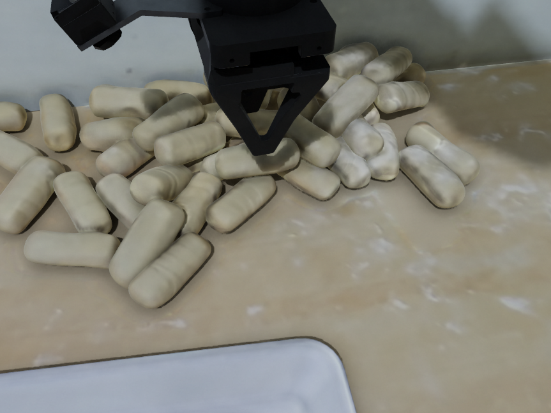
**Tell me how far into the scene the surface at (x=501, y=191) sits, measured from the camera.**
18.0 inches

**What is the direct line distance between the surface at (x=230, y=409) and the dough roll at (x=160, y=276)?**
3.8 inches

**Say which is more distant from the camera: the surface at (x=76, y=114) or the dough roll at (x=160, y=276).**
the surface at (x=76, y=114)

**Determine whether the surface at (x=56, y=71) is positioned farther from the camera than the surface at (x=241, y=110). Write 1 for yes and 0 for no.**
1

**How much distance separates the camera from the surface at (x=230, y=409)?**
12.8 inches

**Along the viewing direction, how far away is the surface at (x=290, y=275)?**
15.5 inches

**Tell me the distance from the viewpoint to the surface at (x=505, y=231).**
16.9 inches

